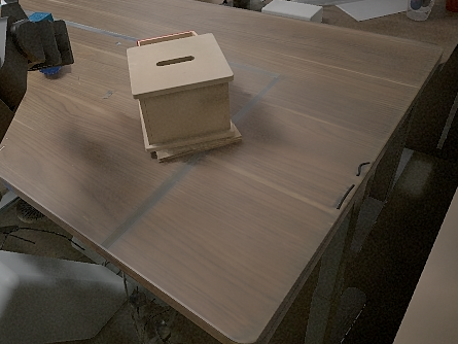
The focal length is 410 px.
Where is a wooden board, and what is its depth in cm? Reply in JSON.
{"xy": [165, 158], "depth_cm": 64.0}
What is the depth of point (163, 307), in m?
1.403
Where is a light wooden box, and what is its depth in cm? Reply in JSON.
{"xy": [190, 74], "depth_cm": 59.9}
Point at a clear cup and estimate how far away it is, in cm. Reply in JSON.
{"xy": [420, 11], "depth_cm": 99.0}
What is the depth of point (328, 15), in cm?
109.0
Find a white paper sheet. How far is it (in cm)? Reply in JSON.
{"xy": [359, 2], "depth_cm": 112.6}
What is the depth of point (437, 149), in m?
1.814
